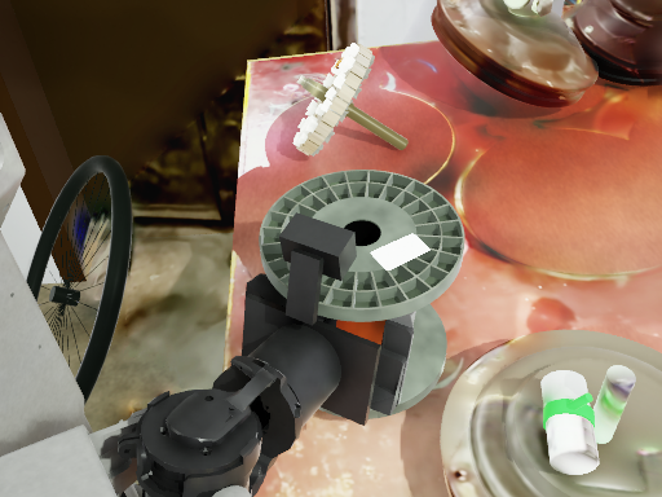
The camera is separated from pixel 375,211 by 52.6 centimeters.
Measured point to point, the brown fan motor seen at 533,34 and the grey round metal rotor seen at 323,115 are 27.4 centimeters apart.
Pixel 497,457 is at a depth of 48.1 centimeters.
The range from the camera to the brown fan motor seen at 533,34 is 82.1 centimeters.
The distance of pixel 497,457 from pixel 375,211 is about 19.4 centimeters.
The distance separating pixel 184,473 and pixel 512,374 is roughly 27.7 centimeters.
